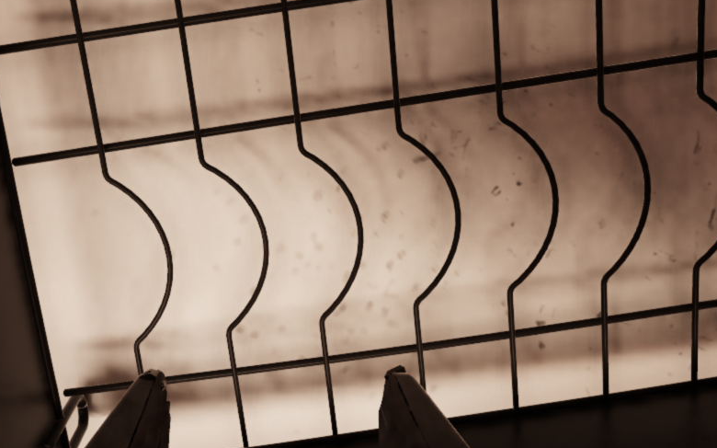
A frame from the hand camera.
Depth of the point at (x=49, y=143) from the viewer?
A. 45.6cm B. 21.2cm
B
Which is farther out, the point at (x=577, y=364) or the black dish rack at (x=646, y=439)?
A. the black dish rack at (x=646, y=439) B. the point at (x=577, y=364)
B
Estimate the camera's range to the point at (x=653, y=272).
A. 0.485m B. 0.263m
B
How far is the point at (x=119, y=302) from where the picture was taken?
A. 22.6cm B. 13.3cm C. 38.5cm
A
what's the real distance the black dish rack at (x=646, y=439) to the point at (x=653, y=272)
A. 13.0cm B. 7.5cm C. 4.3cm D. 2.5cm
B
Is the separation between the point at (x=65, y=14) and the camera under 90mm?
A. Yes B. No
B
